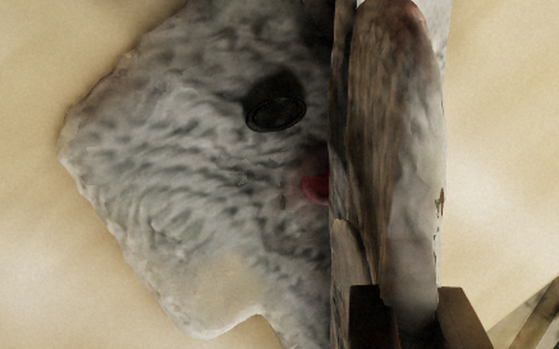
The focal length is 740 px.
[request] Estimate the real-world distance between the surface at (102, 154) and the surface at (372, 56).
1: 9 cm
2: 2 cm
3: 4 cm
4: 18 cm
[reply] 1
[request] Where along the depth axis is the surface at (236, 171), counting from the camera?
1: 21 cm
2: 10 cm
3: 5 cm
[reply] 1
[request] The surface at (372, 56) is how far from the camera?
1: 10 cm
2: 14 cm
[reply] 2
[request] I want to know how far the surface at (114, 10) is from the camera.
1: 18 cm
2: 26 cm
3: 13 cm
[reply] 1
